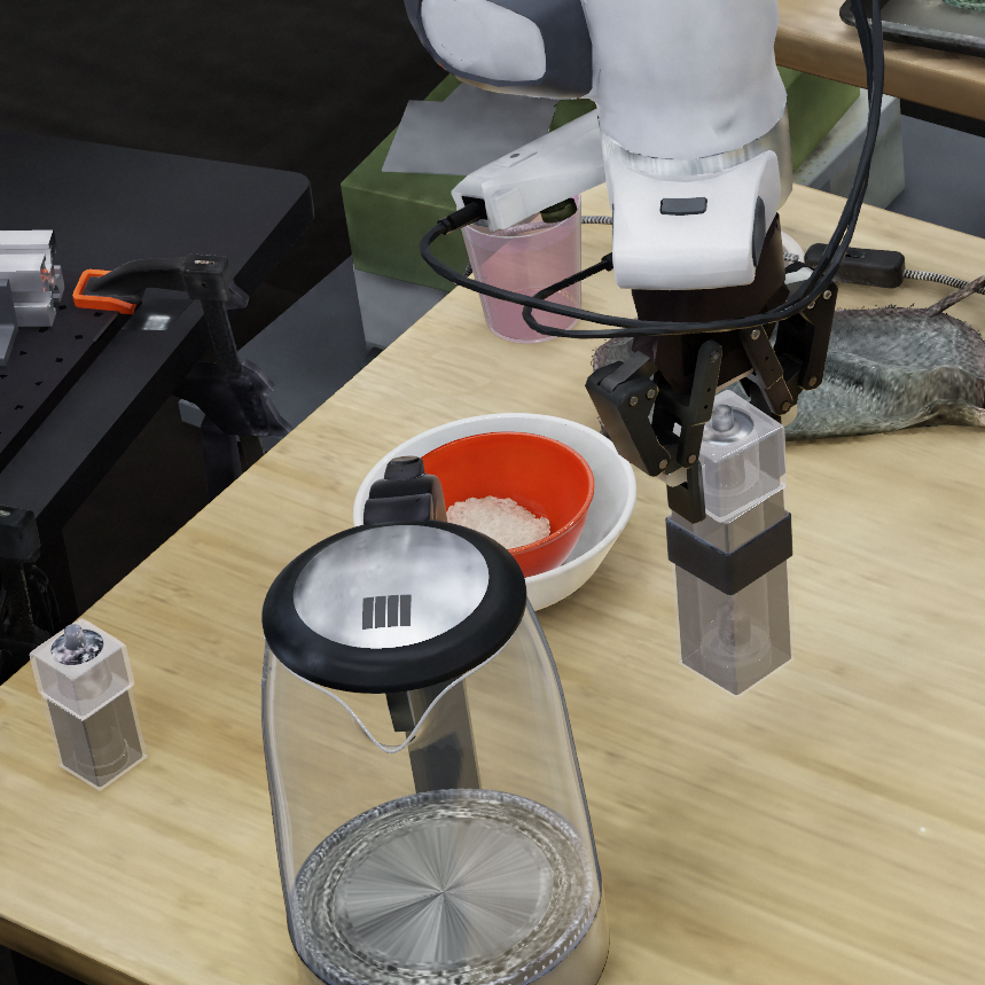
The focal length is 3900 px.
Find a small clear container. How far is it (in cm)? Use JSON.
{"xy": [83, 708], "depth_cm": 204.2}
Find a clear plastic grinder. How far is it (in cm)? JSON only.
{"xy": [736, 536], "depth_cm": 193.4}
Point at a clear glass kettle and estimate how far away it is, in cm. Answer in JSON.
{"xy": [434, 761], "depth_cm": 178.8}
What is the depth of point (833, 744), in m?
2.049
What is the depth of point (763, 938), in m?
1.943
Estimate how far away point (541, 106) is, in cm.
357.0
